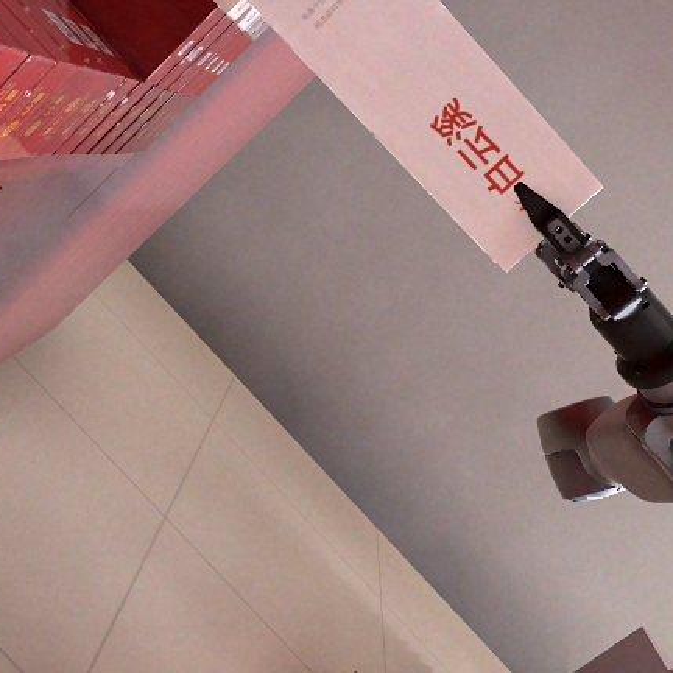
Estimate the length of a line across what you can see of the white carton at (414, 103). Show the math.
Physical span ≈ 9.1 cm
Opposite edges: (377, 139), (477, 43)
Apparent span = √((477 − 377)² + (139 − 43)²) = 139 px
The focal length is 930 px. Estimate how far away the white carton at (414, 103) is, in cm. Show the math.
Depth = focal length × physical span ÷ apparent span = 930 × 9.1 ÷ 139 = 60.9 cm
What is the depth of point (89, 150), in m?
0.877
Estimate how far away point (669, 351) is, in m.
0.703
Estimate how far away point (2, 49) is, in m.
0.483
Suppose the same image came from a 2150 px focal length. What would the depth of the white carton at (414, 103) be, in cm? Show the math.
Depth = focal length × physical span ÷ apparent span = 2150 × 9.1 ÷ 139 = 140.8 cm
